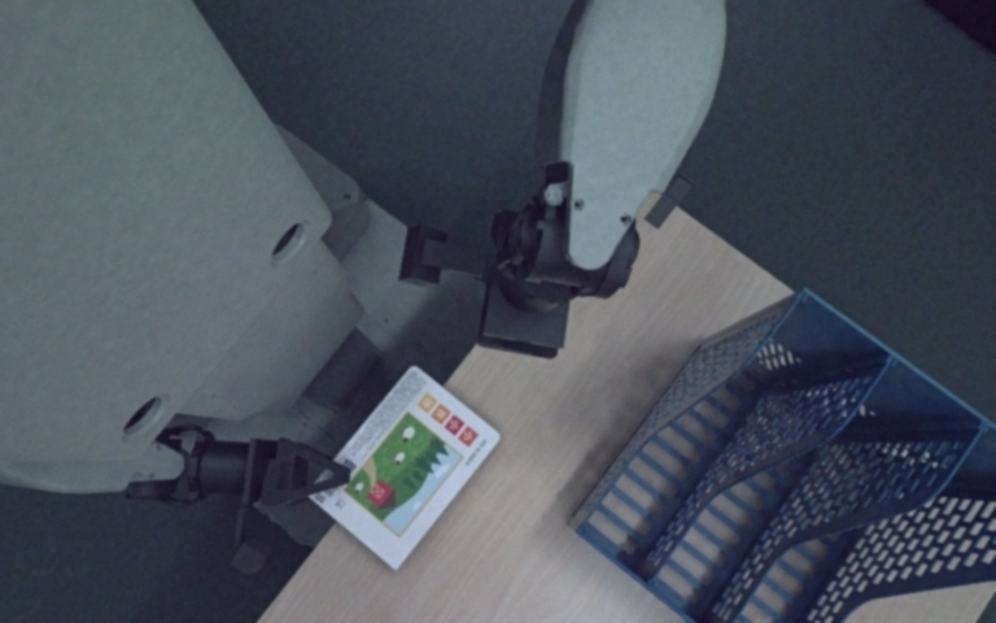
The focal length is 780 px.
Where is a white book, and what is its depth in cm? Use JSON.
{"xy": [388, 483], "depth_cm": 82.7}
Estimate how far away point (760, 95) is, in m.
1.615
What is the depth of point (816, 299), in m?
0.596
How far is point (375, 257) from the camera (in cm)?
128.5
